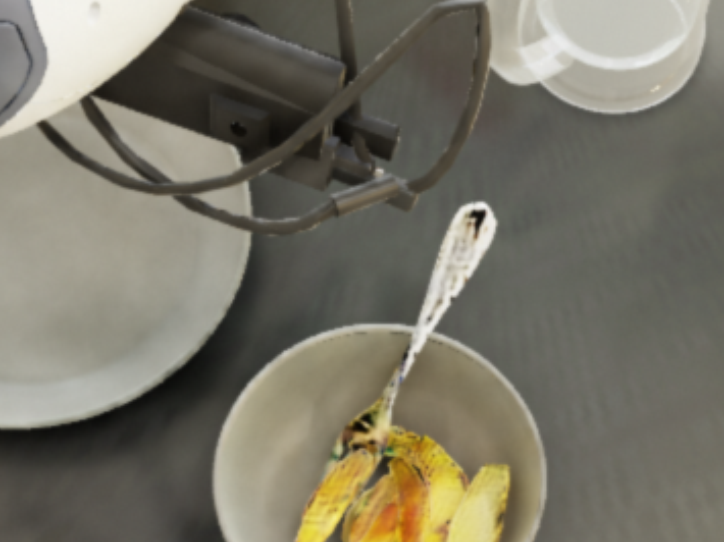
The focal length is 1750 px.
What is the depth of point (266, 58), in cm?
54.0
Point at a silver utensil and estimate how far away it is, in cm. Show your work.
Position in the image: (449, 272)
Opposite edges: (363, 441), (483, 204)
Apparent size = √((483 - 363)² + (441 - 204)²) = 266 px
Real size ≈ 11.8 cm
Depth = focal length · real size / apparent size = 1750 · 11.8 / 266 = 77.6 cm
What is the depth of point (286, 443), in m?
0.772
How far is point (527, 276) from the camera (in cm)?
83.3
